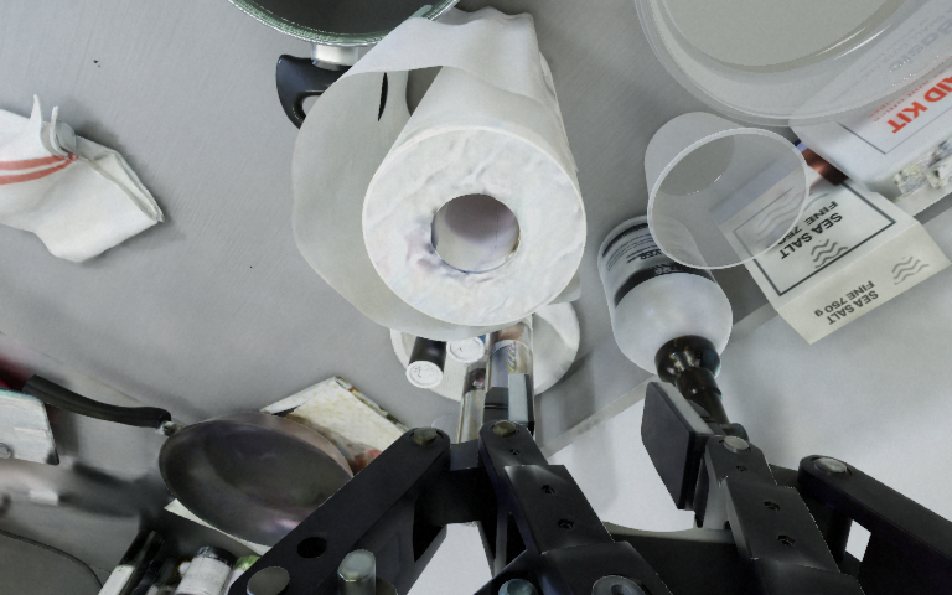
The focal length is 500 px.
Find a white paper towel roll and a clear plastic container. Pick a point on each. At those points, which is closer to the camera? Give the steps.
White paper towel roll: pixel (417, 243), depth ≈ 23.7 cm
Clear plastic container: pixel (705, 163), depth ≈ 48.3 cm
Comparison: 23.7 < 48.3
Answer: white paper towel roll
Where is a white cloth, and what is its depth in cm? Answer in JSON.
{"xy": [74, 212], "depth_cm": 55.3}
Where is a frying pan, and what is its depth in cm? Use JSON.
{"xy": [236, 479], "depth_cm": 84.2}
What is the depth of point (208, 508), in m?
0.833
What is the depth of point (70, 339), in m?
0.688
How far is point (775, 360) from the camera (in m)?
0.435
